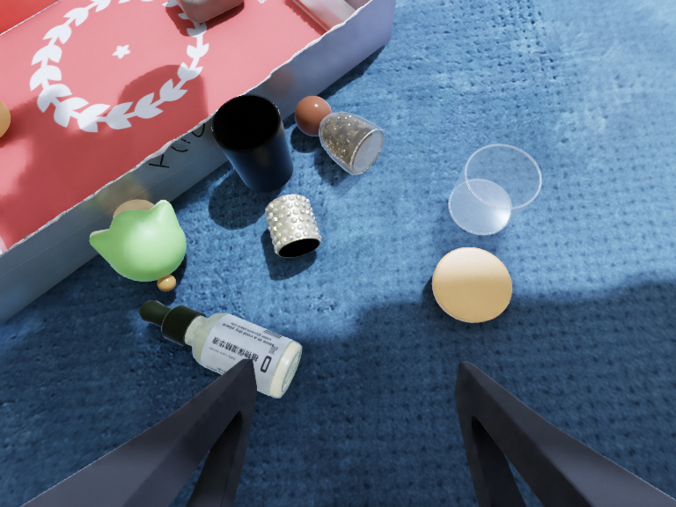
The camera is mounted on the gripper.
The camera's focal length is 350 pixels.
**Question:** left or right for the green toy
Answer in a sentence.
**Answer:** Measured against the claw, the green toy lies left.

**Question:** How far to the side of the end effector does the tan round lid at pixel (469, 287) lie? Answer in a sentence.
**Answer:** The left-right offset of the tan round lid at pixel (469, 287) with respect to the end effector is 58 mm right.

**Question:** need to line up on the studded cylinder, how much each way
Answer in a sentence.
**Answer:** Lining up the fingers on the studded cylinder means moving them 28 mm left and 19 mm up.

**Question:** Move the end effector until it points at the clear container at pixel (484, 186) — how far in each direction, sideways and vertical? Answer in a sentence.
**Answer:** For the TCP to aim directly at the clear container at pixel (484, 186), the required in-plane correction is 77 mm right and 28 mm up.

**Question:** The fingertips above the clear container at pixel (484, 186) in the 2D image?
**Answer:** No.

